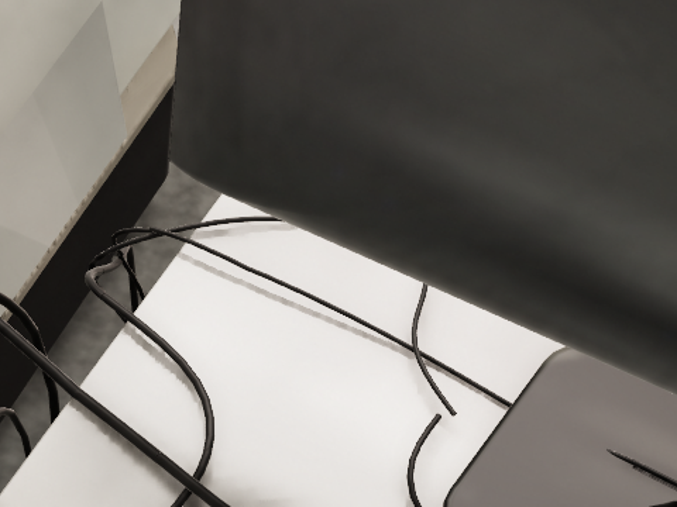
- Tell me: point (2, 151) or point (391, 255), which is nearer the camera? Reply in plain English.
- Point (391, 255), it seems.
- Tell me: point (35, 335) or point (645, 365), which is nearer the camera? Reply in plain English.
- Point (645, 365), it seems.
- What's the distance to point (406, 141) from the camera position? Reply in plain English.
- Point (406, 141) sits about 88.7 centimetres away.
- Measure the straight-line distance from point (645, 365) to point (35, 335). Reply in plain English.
- Just about 43.6 centimetres.
- Check whether the distance from the camera to point (354, 85) is below 50 centimetres. Yes or no?
- No
- Give me the depth of point (264, 45). Reply in plain English.
- Point (264, 45) sits about 89.6 centimetres away.
- How far from point (264, 45) is point (406, 141)? Reply in plain English.
- Roughly 6.4 centimetres in a straight line.
